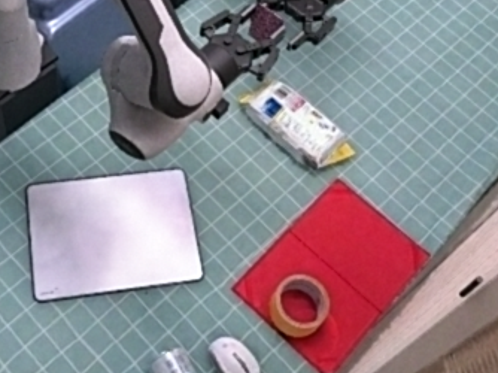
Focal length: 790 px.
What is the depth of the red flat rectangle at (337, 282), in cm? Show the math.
Real size ≈ 22.5 cm
Edge pixels: (281, 235), (379, 317)
Size in pixels = sqrt((379 - 281)^2 + (317 - 235)^2) = 128 px
Depth = focal length * real size / size in pixels = 790 * 22.5 / 128 = 138.9 cm
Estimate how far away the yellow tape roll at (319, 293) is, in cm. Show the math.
Real size ≈ 10.5 cm
Edge pixels: (277, 326), (320, 283)
Size in pixels = sqrt((320 - 277)^2 + (326 - 283)^2) = 61 px
Depth = focal length * real size / size in pixels = 790 * 10.5 / 61 = 136.0 cm
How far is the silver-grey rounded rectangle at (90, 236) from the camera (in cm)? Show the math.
Real size ≈ 30.2 cm
Edge pixels: (28, 244), (195, 223)
Size in pixels = sqrt((195 - 28)^2 + (244 - 223)^2) = 168 px
Depth = focal length * real size / size in pixels = 790 * 30.2 / 168 = 142.0 cm
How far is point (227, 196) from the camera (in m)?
1.499
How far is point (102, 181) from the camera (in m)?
1.480
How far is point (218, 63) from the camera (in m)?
1.223
